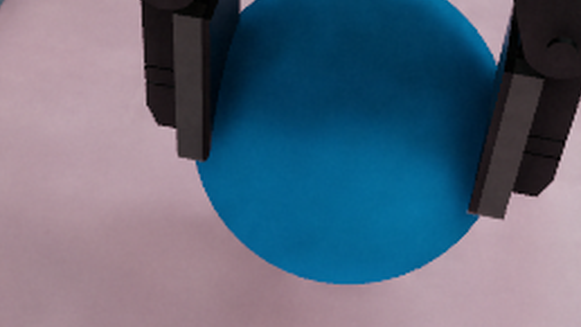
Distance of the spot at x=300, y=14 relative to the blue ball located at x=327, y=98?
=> 1.8 cm.
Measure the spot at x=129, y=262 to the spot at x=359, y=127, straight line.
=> 11.1 cm.
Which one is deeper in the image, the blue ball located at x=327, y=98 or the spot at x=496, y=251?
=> The spot at x=496, y=251.
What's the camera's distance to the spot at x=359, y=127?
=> 21.1 cm.
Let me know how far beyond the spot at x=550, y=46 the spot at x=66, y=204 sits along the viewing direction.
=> 12.7 cm.
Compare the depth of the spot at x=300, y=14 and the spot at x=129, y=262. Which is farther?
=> The spot at x=129, y=262.
